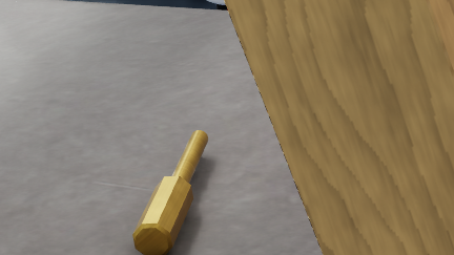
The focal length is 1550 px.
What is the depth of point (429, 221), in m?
0.213
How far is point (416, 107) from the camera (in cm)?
20.6
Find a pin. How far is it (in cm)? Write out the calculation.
Pixel: (155, 235)
Edges: (157, 185), (191, 202)
Apparent size = √((191 − 157)² + (202 − 185)²) = 38 px
Real size ≈ 1.2 cm
Distance = focal length × real size ÷ apparent size = 1550 × 1.2 ÷ 38 = 48.9 cm
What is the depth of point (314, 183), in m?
0.220
